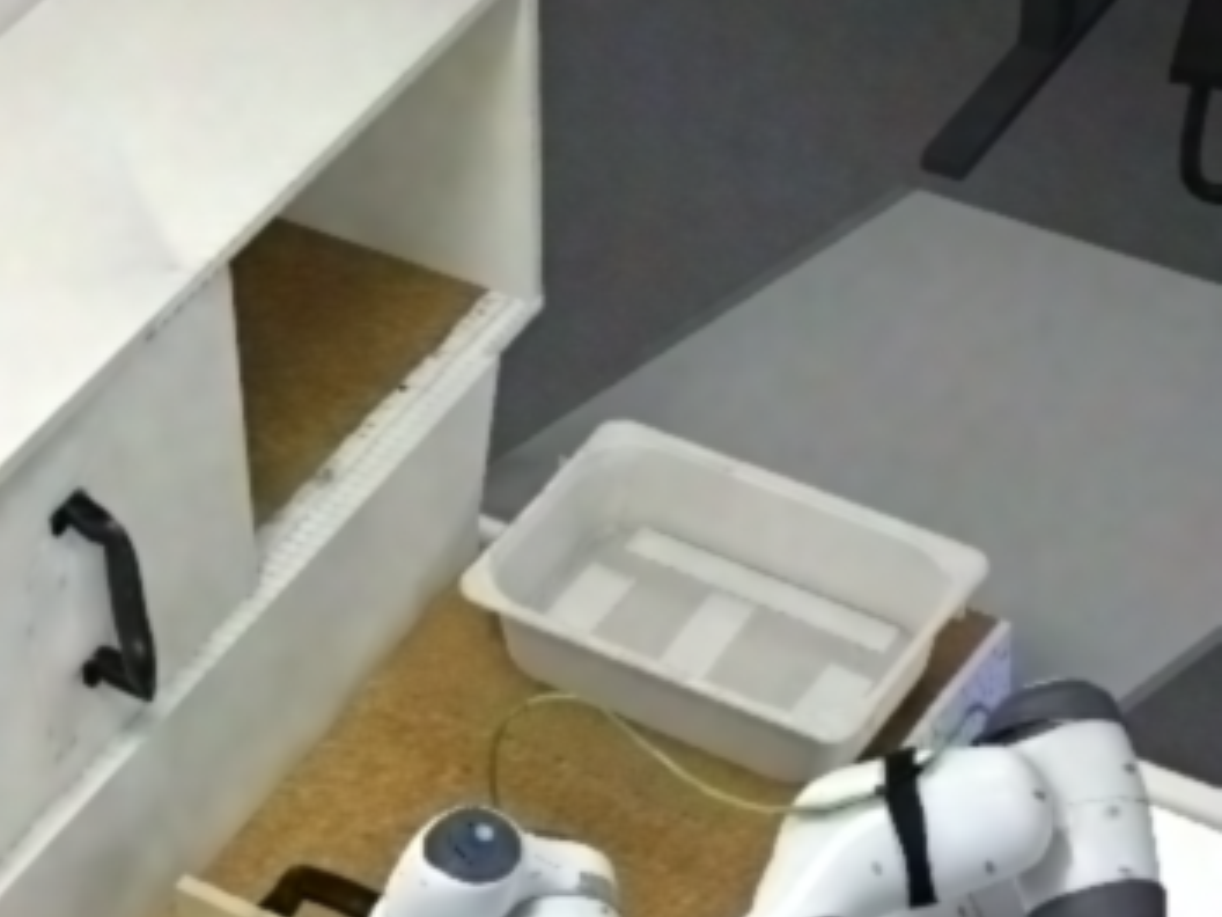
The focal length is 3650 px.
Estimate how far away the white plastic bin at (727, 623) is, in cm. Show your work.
Actual span ≈ 40.9 cm
Edge pixels: (517, 515), (915, 681)
Apparent span = √((915 − 517)² + (681 − 515)²) = 431 px
Depth = focal length × actual span ÷ apparent span = 3650 × 40.9 ÷ 431 = 346.4 cm
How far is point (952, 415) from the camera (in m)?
3.966
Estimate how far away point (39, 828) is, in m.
3.046
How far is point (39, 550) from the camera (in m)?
2.900
